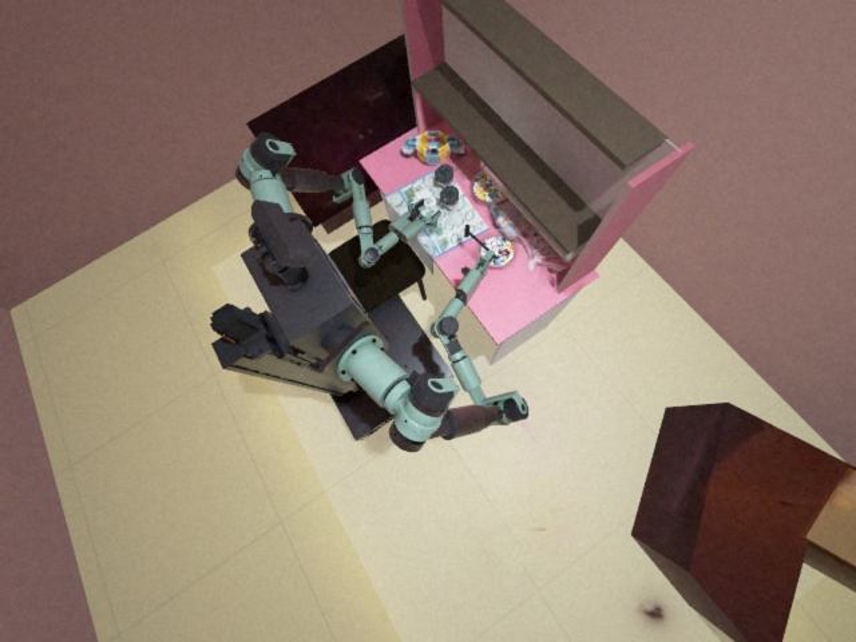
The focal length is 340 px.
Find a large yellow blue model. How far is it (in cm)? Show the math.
Position in the image: (435, 157)
Endpoints: (402, 147), (464, 147)
Size in the image = 464 − 402 = 62 px
Actual size ≈ 27.3 cm
Depth = focal length × actual size ÷ size in the image = 340 × 27.3 ÷ 62 = 149.7 cm
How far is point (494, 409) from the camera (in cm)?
97.2
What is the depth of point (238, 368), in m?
0.905
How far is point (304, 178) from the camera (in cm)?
111.3
